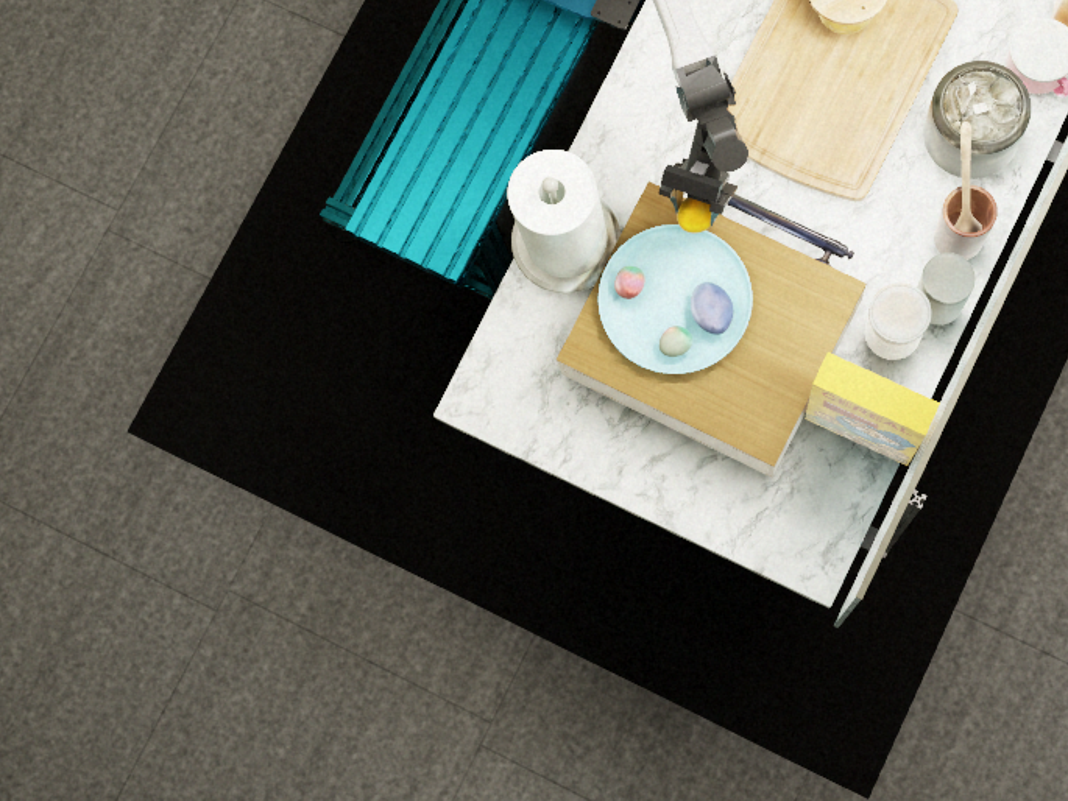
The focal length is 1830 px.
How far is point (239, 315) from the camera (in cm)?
387.1
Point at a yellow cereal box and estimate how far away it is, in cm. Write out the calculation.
Position in the image: (897, 419)
Edges: (812, 383), (926, 435)
Size in pixels = √((926 - 812)² + (435 - 383)²) = 125 px
True size ≈ 18.7 cm
Depth = focal length · true size / size in pixels = 1830 · 18.7 / 125 = 273.8 cm
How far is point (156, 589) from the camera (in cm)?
375.4
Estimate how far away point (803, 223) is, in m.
3.135
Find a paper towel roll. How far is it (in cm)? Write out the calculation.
Position in the image: (560, 240)
Edges: (517, 227), (599, 199)
Size in pixels = √((599 - 517)² + (227 - 199)²) = 87 px
True size ≈ 13.7 cm
Depth = focal length · true size / size in pixels = 1830 · 13.7 / 87 = 288.2 cm
